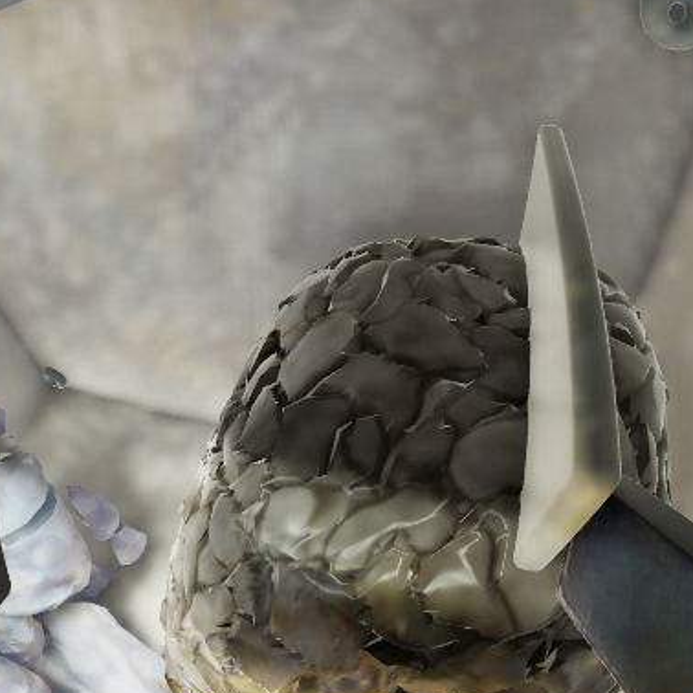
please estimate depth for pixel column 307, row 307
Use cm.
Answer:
12.4 centimeters
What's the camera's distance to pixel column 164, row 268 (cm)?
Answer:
20.4 centimeters
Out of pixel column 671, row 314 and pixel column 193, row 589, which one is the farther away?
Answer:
Pixel column 671, row 314
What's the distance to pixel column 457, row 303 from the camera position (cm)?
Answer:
10.9 centimeters
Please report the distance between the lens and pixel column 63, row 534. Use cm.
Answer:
18.5 centimeters
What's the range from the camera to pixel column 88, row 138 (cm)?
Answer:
16.2 centimeters
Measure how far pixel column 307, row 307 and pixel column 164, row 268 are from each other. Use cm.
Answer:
10.7 centimeters
